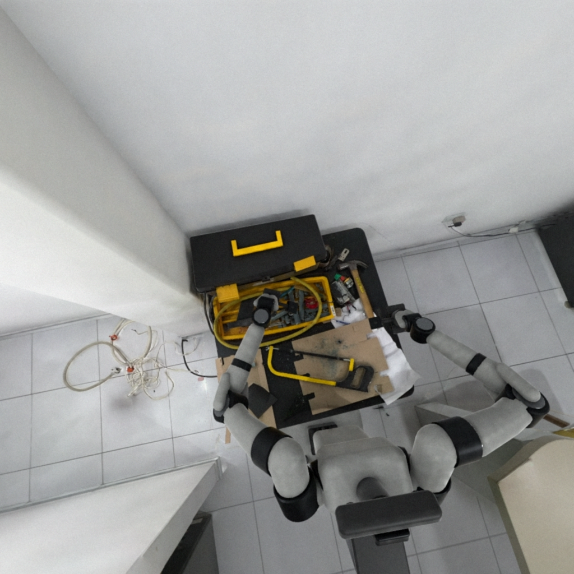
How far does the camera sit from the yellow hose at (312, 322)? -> 47.3 inches
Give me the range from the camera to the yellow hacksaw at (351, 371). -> 46.7 inches
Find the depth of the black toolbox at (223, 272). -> 41.9 inches
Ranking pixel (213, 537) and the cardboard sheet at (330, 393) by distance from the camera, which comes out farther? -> pixel (213, 537)
